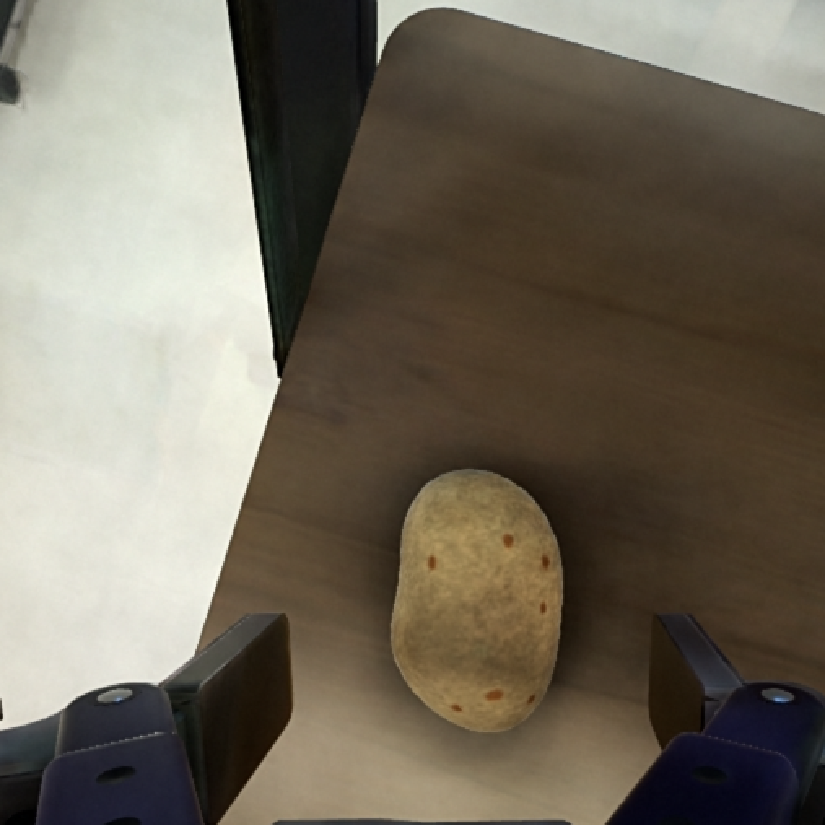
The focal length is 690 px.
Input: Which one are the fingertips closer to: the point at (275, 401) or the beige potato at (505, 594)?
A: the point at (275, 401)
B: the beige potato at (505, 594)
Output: B
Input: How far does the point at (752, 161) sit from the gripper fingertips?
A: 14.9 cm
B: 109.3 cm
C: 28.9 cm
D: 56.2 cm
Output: A
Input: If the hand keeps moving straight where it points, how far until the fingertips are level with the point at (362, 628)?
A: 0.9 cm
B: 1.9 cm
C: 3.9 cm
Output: C
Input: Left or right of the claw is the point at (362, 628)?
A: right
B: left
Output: B
